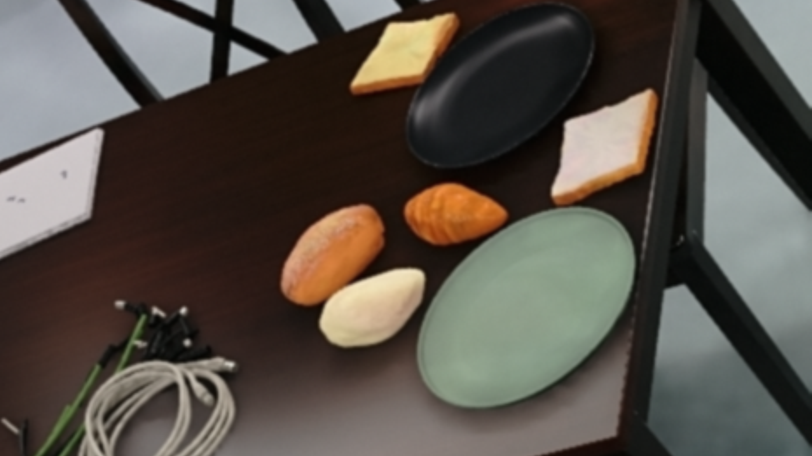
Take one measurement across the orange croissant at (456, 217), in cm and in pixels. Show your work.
Actual size ~ 6.7 cm
Edges: (448, 183), (462, 240)
Size in pixels = sqrt((462 - 448)**2 + (240 - 183)**2) = 59 px
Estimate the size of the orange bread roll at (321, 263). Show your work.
Actual size ~ 14.0 cm
Edges: (288, 297), (375, 210)
Size in pixels = sqrt((375 - 288)**2 + (297 - 210)**2) = 123 px
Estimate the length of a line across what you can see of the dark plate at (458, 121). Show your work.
Actual size ~ 25.5 cm
Edges: (414, 155), (586, 17)
Size in pixels = sqrt((586 - 414)**2 + (155 - 17)**2) = 221 px
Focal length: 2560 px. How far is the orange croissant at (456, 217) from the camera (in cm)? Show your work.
Depth = focal length * actual size / size in pixels = 2560 * 6.7 / 59 = 290.7 cm
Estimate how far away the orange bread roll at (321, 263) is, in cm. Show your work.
Depth = focal length * actual size / size in pixels = 2560 * 14.0 / 123 = 291.4 cm
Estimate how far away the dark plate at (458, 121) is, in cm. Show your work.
Depth = focal length * actual size / size in pixels = 2560 * 25.5 / 221 = 295.4 cm
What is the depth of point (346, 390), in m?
2.773
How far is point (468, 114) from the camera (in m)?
2.990
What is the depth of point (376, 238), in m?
2.893
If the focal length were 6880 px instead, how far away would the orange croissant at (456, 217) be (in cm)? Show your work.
Depth = focal length * actual size / size in pixels = 6880 * 6.7 / 59 = 781.3 cm
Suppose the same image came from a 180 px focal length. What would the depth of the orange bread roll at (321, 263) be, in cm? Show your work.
Depth = focal length * actual size / size in pixels = 180 * 14.0 / 123 = 20.5 cm
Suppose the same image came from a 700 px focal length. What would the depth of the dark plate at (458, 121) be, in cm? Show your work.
Depth = focal length * actual size / size in pixels = 700 * 25.5 / 221 = 80.8 cm
